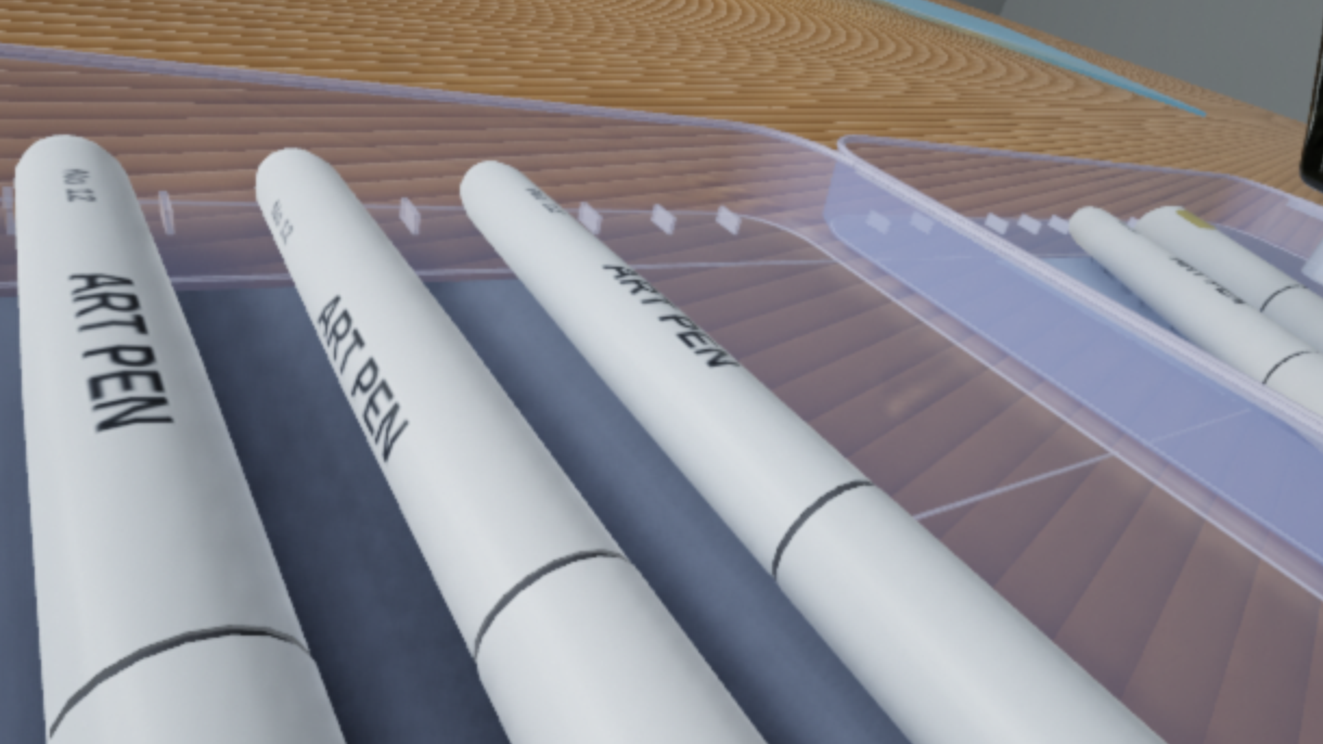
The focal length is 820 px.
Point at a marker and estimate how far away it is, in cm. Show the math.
Location: (1219, 319)
Edge pixels: (1169, 325), (1203, 273)
Size in the image = √((1203 - 1169)² + (325 - 273)²) = 62 px
Real size ≈ 1.2 cm
Distance = focal length × real size / size in the image = 820 × 1.2 / 62 = 15.9 cm
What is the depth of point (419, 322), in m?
0.071
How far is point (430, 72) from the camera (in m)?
0.194
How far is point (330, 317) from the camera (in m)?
0.074
